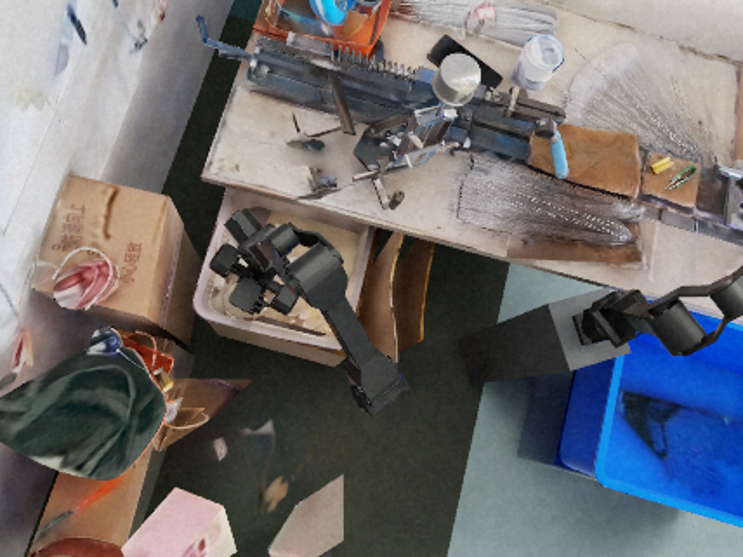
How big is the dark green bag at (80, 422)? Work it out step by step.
Actual span ≈ 23.0 cm
Edge pixels: (48, 369), (114, 478)
Span in pixels = √((114 - 48)² + (478 - 369)²) = 127 px
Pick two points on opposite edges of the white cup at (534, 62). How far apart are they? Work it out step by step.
Actual span ≈ 7.8 cm
Edge pixels: (520, 53), (553, 74)
Span in pixels = √((553 - 520)² + (74 - 53)²) = 39 px
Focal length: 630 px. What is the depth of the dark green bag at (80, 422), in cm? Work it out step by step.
Depth = focal length × actual span / span in pixels = 630 × 23.0 / 127 = 114.1 cm
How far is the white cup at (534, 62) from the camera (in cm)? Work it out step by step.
Depth = focal length × actual span / span in pixels = 630 × 7.8 / 39 = 126.0 cm
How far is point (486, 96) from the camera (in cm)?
117.8
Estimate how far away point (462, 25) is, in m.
1.348
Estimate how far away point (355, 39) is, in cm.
132.1
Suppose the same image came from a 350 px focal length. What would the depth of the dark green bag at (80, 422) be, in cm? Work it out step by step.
Depth = focal length × actual span / span in pixels = 350 × 23.0 / 127 = 63.4 cm
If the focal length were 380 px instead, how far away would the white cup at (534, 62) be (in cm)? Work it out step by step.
Depth = focal length × actual span / span in pixels = 380 × 7.8 / 39 = 76.0 cm
